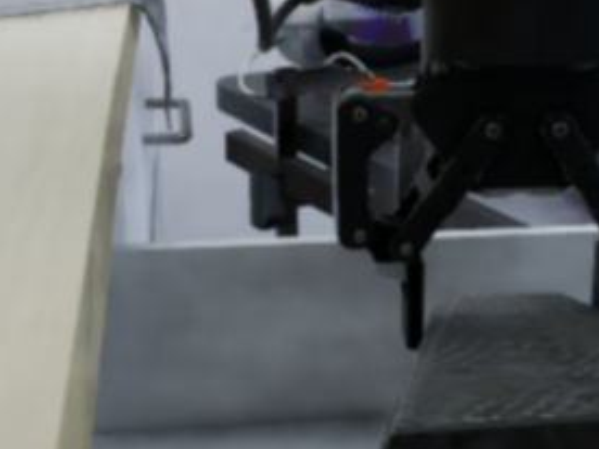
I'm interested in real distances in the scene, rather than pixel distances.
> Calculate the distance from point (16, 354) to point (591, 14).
Roughly 246 millimetres.
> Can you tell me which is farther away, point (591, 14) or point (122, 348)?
My answer is point (122, 348).
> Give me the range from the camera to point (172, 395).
Around 589 millimetres.
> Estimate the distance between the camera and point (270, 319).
It's 581 millimetres away.
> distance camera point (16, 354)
It's roughly 276 millimetres from the lens.
